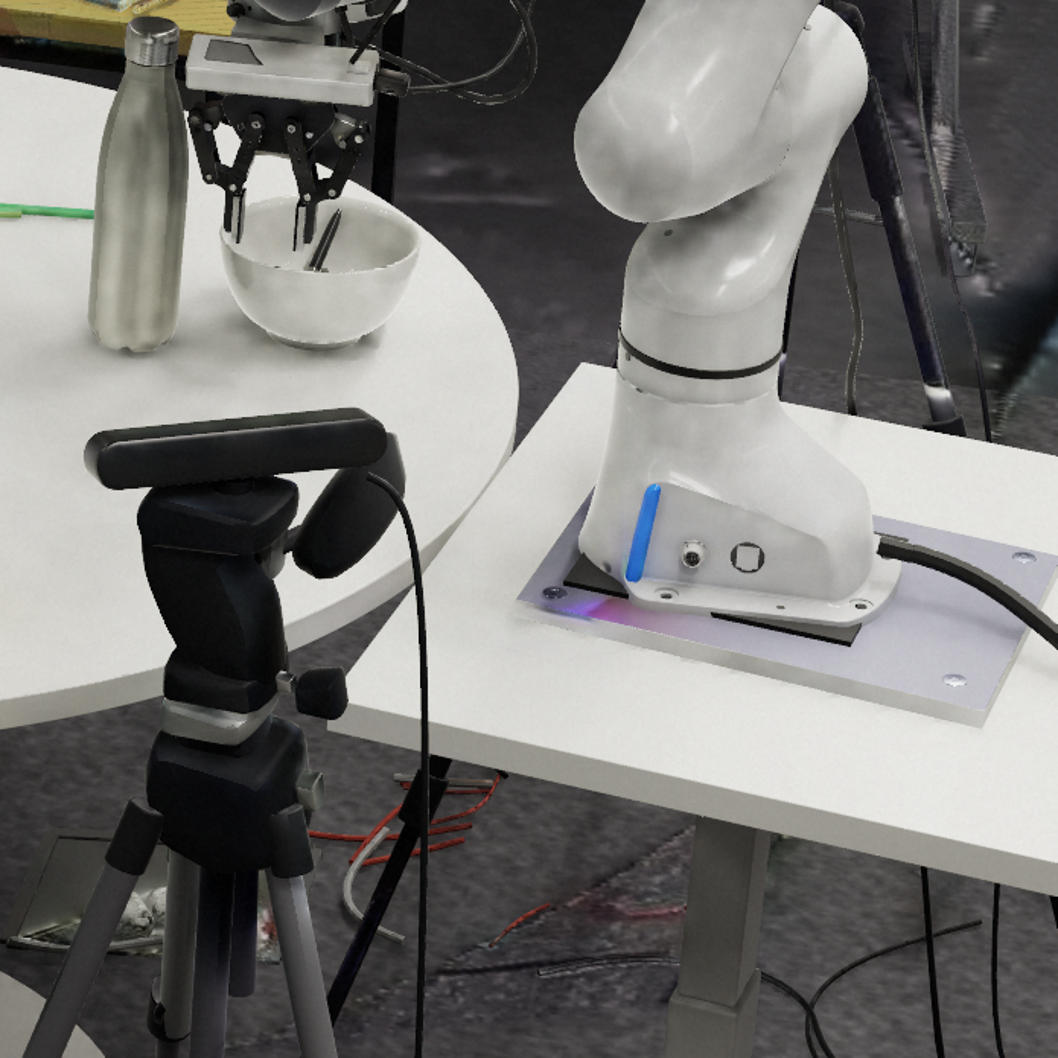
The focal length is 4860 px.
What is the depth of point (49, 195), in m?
3.929
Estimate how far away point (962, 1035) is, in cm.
424.0
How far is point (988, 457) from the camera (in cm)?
359.5
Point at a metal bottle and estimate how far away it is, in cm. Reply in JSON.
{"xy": [124, 299], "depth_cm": 363.9}
